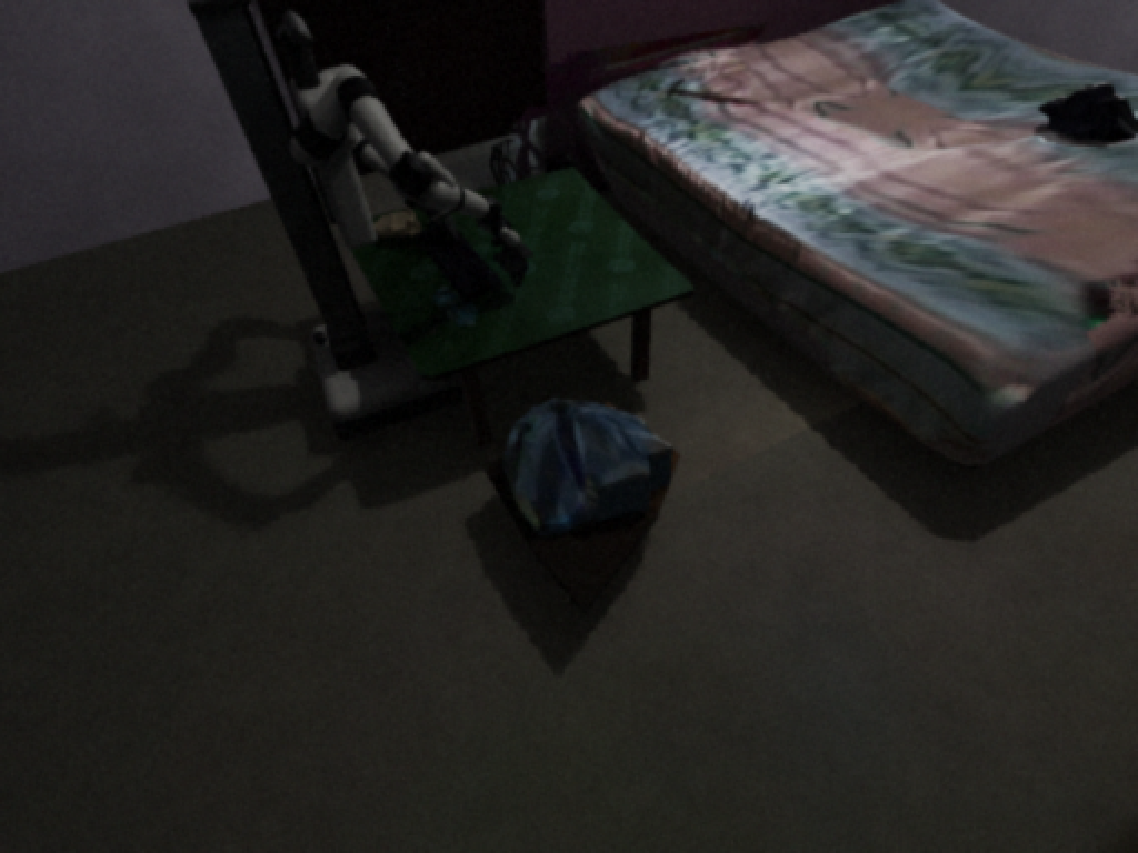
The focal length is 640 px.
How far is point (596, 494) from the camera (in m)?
1.570
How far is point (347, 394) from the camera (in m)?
2.013
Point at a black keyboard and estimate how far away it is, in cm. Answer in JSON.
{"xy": [454, 267], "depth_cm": 201.1}
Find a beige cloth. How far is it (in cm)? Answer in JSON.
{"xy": [387, 227], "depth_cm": 220.6}
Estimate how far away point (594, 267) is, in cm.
200.3
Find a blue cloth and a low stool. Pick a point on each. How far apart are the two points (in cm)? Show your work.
Blue cloth: pixel (583, 476), depth ≈ 161.1 cm
Low stool: pixel (579, 549), depth ≈ 159.4 cm
Difference in the image plane ≈ 18.2 cm
Depth difference = 161.1 − 159.4 = 1.7 cm
Total distance = √(difference in the image plane² + depth difference²) = √(18.2² + 1.7²) = 18.3 cm
